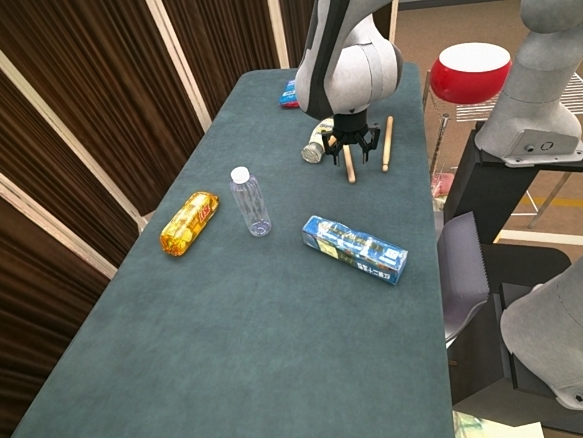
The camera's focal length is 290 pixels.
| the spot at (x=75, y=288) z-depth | 0.85 meters |
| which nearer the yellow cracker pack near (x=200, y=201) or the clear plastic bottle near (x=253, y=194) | the clear plastic bottle |
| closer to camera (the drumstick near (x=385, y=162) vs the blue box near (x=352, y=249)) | the blue box |
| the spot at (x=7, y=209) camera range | 0.68 meters |
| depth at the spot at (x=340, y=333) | 0.53 meters |
